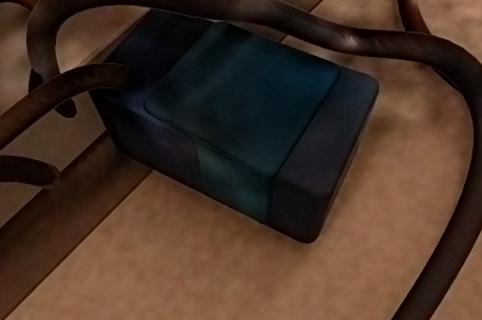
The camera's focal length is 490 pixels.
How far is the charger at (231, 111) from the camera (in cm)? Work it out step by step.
Physical size ≈ 14.8 cm
Opposite edges: (107, 56), (350, 165)
Size in the image = sqrt((350 - 107)^2 + (165 - 56)^2) = 266 px
Distance = focal length * physical size / size in the image = 490 * 14.8 / 266 = 27.3 cm
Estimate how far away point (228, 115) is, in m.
0.257
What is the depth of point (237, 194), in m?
0.281
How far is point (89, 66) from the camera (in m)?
0.253
